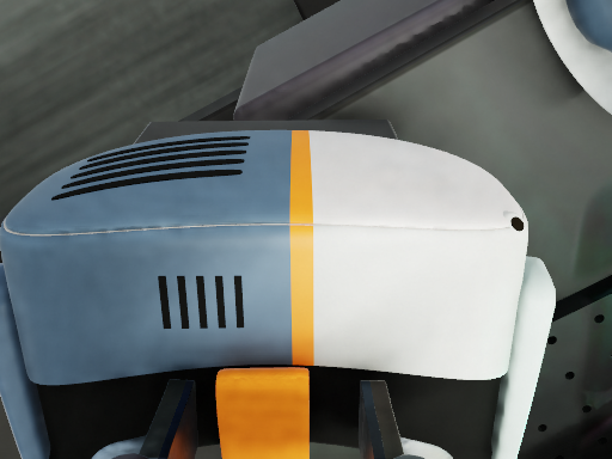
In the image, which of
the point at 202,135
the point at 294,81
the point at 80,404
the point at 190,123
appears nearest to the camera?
the point at 80,404

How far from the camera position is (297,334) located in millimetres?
183

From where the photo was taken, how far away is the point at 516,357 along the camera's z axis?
20.7 centimetres

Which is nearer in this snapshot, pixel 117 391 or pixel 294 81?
pixel 117 391

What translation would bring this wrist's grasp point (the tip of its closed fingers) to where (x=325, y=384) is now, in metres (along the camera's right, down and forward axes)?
(0.014, -0.006, 0.001)

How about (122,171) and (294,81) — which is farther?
(294,81)

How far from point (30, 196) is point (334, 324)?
0.103 m

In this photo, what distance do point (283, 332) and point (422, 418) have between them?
54 millimetres

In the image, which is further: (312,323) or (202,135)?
(202,135)

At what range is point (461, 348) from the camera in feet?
0.629

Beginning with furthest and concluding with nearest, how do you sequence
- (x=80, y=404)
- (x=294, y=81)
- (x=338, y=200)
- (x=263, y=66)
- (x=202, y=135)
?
(x=263, y=66) > (x=294, y=81) > (x=202, y=135) > (x=80, y=404) > (x=338, y=200)

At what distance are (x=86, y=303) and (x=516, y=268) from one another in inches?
4.79

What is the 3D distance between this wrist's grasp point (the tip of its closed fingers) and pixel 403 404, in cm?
3.7

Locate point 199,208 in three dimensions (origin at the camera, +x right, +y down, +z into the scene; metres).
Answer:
(-0.028, -0.006, 0.176)

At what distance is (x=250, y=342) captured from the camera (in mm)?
184

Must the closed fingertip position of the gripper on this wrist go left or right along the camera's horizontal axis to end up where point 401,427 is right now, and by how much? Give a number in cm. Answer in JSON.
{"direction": "right", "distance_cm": 3.7}

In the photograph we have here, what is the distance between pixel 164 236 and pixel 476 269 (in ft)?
0.277

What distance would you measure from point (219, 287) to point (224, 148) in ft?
0.182

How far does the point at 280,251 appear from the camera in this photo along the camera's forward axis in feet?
0.568

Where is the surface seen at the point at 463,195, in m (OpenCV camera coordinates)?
(0.046, -0.010, 0.193)

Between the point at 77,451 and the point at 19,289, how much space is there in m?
0.058

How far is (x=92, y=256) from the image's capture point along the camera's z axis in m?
0.175

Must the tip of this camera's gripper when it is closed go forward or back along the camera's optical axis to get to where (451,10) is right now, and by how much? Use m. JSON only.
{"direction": "forward", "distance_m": 0.119}

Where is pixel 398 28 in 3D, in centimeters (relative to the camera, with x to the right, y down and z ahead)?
(4.4, -9.6, 31.6)

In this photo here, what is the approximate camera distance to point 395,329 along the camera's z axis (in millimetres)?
184

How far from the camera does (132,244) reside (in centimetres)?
17.3

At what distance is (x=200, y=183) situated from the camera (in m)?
0.187
